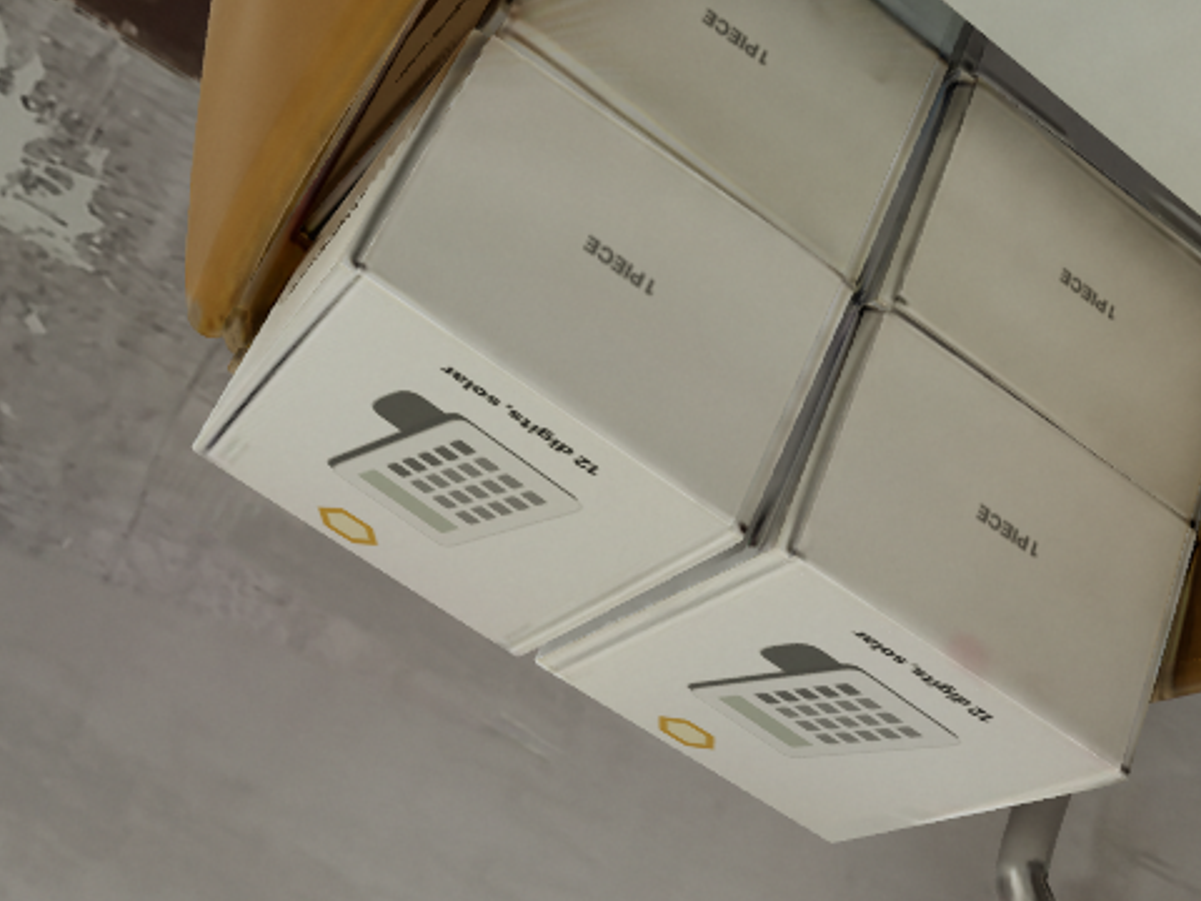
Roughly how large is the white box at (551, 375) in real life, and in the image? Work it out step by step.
Real size: about 14.2 cm
Edges: (323, 230), (757, 506)
Size in pixels = sqrt((757 - 323)^2 + (506 - 230)^2) = 514 px
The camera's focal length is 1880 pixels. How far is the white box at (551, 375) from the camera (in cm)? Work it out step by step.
Depth = focal length * real size / size in pixels = 1880 * 14.2 / 514 = 51.9 cm
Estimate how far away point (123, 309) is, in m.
0.853
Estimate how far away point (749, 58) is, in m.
0.528
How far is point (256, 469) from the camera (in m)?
0.591
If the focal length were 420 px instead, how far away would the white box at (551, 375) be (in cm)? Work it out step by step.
Depth = focal length * real size / size in pixels = 420 * 14.2 / 514 = 11.6 cm
